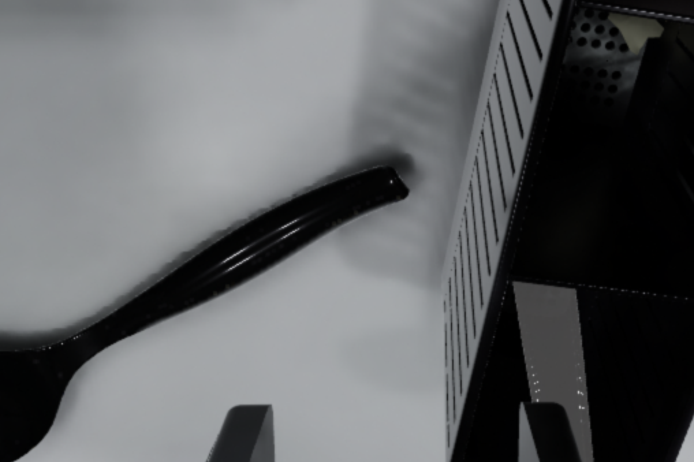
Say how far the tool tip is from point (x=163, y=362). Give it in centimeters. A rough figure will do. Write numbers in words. twenty-four centimetres
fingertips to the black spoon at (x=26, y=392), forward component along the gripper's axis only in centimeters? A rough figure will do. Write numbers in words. twenty centimetres
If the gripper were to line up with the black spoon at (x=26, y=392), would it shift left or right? left
